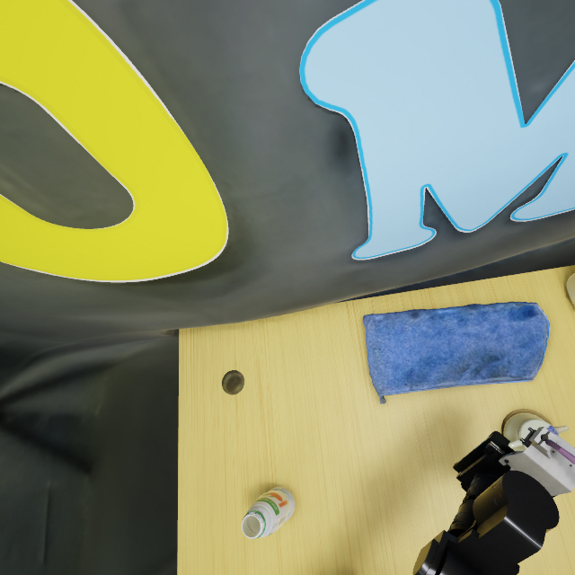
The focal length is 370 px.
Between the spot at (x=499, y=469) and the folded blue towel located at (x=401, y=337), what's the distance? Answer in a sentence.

The straight-line distance between the spot at (x=499, y=469) and the folded blue towel located at (x=401, y=337) is 37.2 cm.

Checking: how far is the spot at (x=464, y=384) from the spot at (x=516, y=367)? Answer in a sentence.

Between the spot at (x=464, y=384) and the spot at (x=516, y=367), the distance is 11.2 cm.

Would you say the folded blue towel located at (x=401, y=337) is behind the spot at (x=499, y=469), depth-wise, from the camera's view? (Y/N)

Y

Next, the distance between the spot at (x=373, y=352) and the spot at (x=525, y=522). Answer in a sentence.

The spot at (x=373, y=352) and the spot at (x=525, y=522) sit about 48.3 cm from each other.

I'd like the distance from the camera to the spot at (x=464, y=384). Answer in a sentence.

The distance from the camera to the spot at (x=464, y=384) is 79.3 cm.

